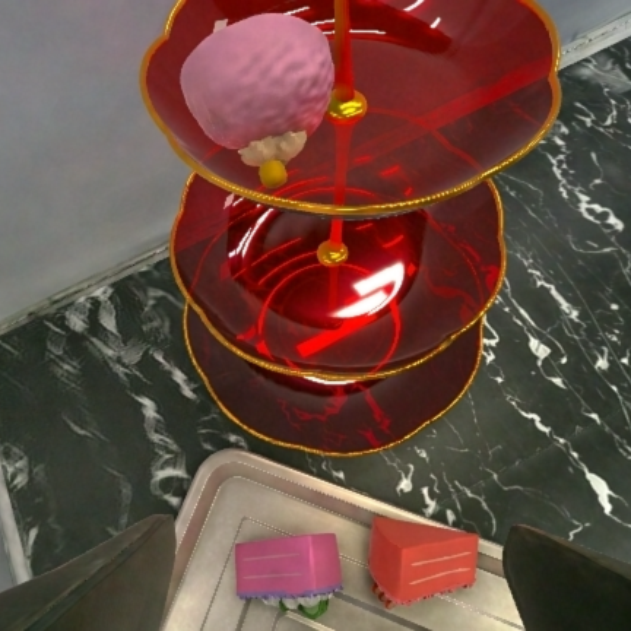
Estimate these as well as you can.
gap fingertips the pink purple cake slice at 269,561 (m):
0.224
gap fingertips the red cake slice at 411,548 (m):
0.199
gap fingertips the point at 590,469 (m):
0.316
gap fingertips the pink round cake at 262,116 (m):
0.127
gap fingertips the point at 120,368 (m):
0.327
gap fingertips the point at 105,465 (m):
0.305
